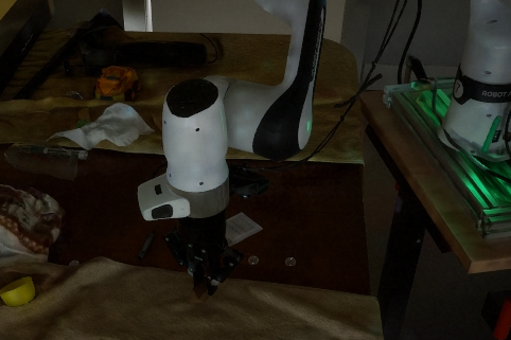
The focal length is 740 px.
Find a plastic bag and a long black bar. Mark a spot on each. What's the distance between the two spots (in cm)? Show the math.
Plastic bag: at (28, 154), depth ~ 151.5 cm
Long black bar: at (78, 31), depth ~ 194.2 cm
Offset in the image plane ~ 38.4 cm
Depth offset = 194.2 - 151.5 = 42.7 cm
Straight-line distance = sqrt(offset in the image plane**2 + depth offset**2) = sqrt(38.4**2 + 42.7**2) = 57.4 cm
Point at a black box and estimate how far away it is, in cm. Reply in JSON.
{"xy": [31, 14], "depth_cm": 197.2}
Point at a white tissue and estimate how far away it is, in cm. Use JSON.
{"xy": [117, 119], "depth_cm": 159.6}
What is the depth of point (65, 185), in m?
1.493
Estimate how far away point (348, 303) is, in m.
1.194
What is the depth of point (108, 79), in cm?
168.2
